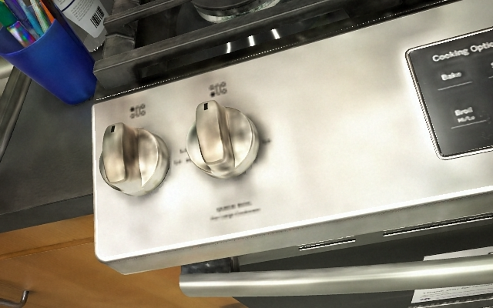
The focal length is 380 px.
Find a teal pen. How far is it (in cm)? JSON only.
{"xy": [35, 23], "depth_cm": 43.8}
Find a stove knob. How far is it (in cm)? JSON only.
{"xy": [219, 138], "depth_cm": 24.5}
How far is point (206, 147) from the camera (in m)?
0.247
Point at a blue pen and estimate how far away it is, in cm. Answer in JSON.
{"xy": [17, 7], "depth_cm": 42.2}
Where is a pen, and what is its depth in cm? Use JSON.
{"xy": [34, 4], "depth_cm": 42.7}
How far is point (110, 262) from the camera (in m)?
0.288
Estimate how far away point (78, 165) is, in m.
0.415
